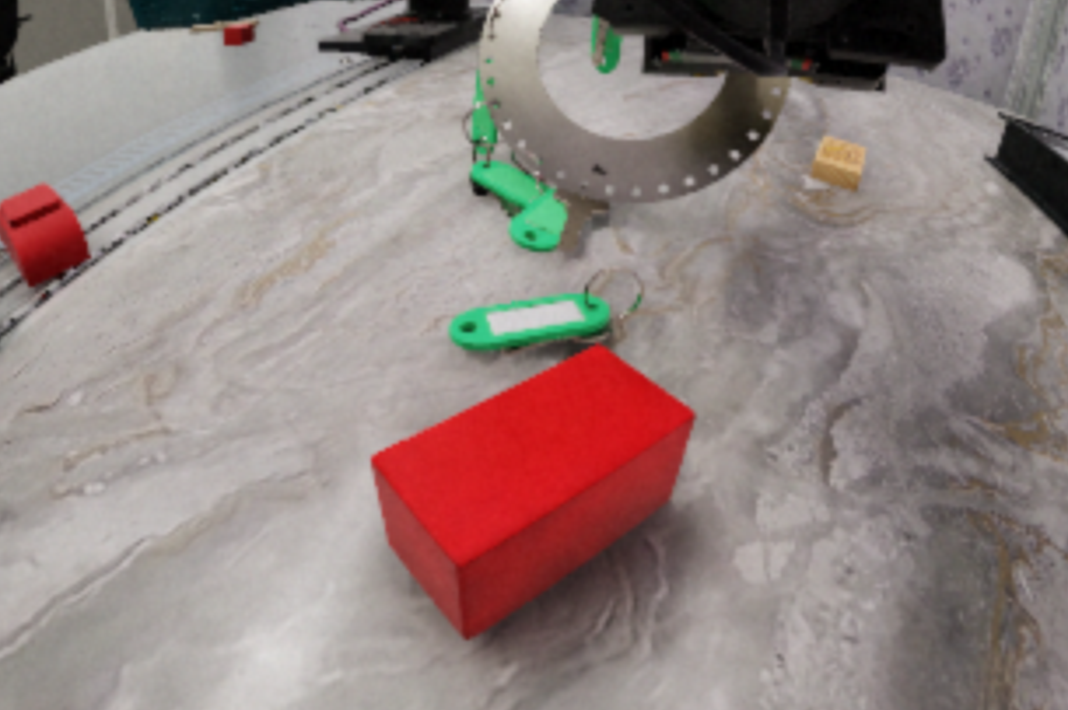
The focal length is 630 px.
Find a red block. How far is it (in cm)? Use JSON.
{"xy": [474, 522], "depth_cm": 10.0}
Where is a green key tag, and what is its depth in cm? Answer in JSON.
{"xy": [565, 323], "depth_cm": 18.9}
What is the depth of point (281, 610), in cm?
11.0
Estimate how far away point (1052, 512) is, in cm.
13.9
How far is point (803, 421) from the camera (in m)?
0.17
